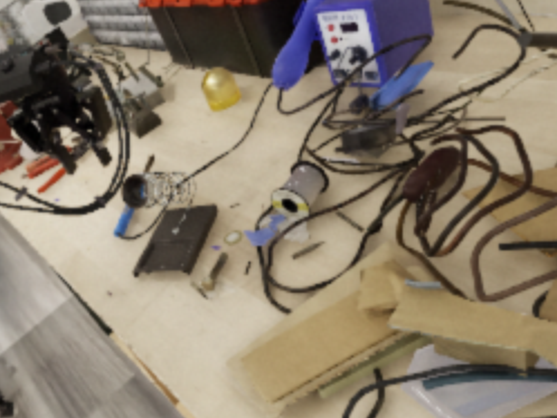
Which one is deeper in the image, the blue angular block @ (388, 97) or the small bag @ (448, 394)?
The blue angular block.

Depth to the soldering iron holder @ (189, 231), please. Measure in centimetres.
70.4 cm.

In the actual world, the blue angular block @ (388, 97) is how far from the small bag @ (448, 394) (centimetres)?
45.7 cm.

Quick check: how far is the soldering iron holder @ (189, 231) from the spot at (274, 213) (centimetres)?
11.6 cm.

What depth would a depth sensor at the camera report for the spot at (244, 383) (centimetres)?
48.4 cm.

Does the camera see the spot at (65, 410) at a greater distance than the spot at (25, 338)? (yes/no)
No.

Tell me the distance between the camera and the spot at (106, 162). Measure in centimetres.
68.7 cm.

